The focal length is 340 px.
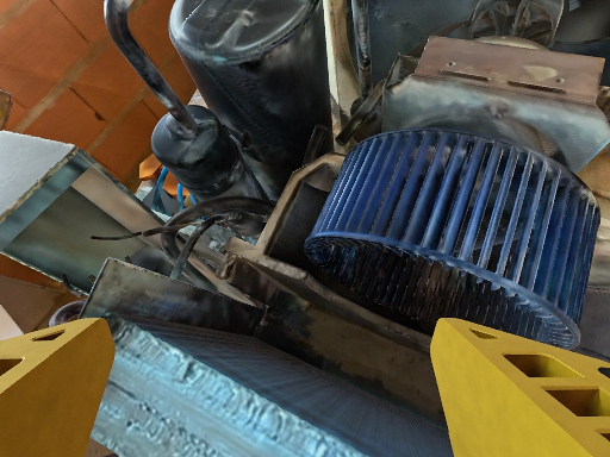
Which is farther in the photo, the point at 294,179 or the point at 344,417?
the point at 294,179

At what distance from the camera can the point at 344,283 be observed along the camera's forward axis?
0.302m

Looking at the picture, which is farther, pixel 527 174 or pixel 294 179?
pixel 294 179

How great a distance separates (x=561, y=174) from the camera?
0.580 ft

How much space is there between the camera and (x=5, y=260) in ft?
3.899

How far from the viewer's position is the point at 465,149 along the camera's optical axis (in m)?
0.180

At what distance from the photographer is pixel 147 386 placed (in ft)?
0.513

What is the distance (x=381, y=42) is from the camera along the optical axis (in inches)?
13.44

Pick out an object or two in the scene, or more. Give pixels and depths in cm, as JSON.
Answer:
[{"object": "blue blower wheel", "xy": [500, 227], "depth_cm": 22.3}, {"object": "blue cable", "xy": [161, 182], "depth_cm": 32.2}, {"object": "small accumulator cylinder", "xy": [199, 148], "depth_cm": 23.1}]

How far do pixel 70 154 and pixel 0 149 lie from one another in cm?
7.8

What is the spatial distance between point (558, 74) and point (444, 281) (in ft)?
0.599

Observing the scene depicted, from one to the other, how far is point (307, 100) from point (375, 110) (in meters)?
0.071

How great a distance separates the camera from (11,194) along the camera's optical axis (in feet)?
0.608

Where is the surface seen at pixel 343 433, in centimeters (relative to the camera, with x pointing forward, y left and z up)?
(14.5, -1.6, -8.7)

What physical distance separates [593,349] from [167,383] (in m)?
0.312

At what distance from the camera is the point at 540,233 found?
0.172m

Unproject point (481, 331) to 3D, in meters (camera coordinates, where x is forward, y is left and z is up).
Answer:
(0.084, -0.044, -0.026)

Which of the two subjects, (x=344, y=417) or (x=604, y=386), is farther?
(x=344, y=417)
